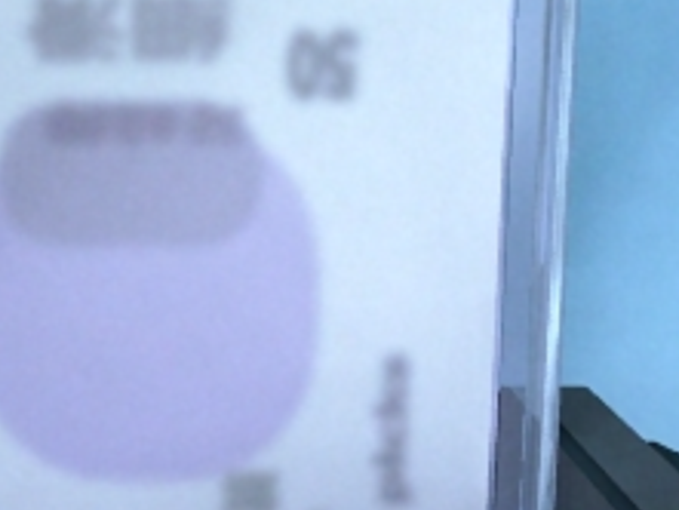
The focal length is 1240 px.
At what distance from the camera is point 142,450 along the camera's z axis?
0.285ft

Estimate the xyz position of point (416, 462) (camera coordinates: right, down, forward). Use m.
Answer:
(0.005, 0.015, 0.090)

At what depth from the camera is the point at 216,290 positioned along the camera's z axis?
0.085m

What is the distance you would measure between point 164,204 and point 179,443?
17 millimetres

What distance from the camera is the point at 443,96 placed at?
0.085 metres

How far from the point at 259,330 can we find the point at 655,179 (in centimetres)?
7.5

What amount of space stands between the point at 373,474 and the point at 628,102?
0.071m

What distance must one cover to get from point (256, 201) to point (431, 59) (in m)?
0.015

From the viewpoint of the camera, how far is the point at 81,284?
0.084m

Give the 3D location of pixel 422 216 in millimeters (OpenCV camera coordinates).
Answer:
(6, -3, 86)

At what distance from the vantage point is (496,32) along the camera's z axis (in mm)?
84

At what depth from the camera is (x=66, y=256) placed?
0.083 meters

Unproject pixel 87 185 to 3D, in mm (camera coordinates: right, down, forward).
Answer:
(-17, -5, 83)

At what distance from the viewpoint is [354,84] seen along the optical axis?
0.084 meters

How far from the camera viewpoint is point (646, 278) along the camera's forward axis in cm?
14.9

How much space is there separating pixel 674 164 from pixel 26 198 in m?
0.088

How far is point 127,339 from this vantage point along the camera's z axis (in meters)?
0.085
